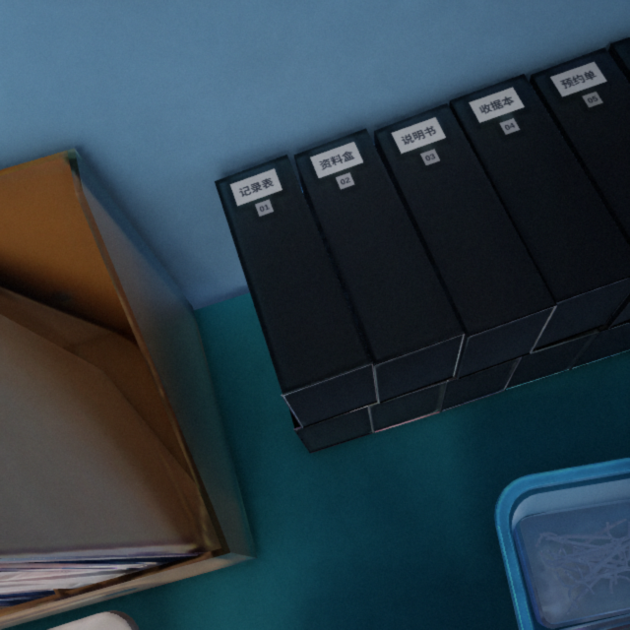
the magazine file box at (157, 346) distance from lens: 47.7cm.
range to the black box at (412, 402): 54.9cm.
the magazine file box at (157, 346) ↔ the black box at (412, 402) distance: 21.3cm.
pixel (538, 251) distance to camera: 44.4cm.
